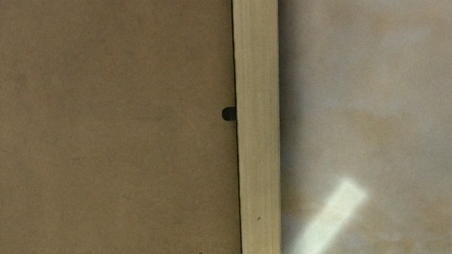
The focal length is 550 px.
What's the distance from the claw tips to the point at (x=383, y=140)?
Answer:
4.0 inches away.
